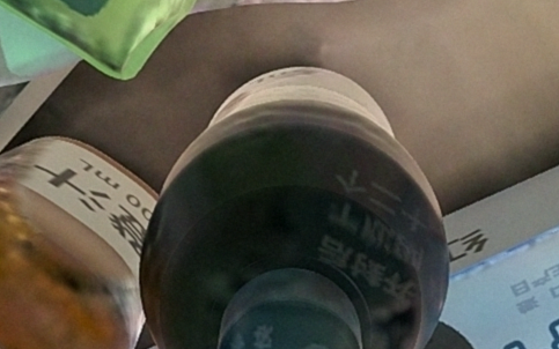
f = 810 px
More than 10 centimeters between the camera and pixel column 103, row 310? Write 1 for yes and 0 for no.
1
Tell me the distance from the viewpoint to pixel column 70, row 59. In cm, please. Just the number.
21.4
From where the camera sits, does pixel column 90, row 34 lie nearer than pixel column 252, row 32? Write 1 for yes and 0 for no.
1
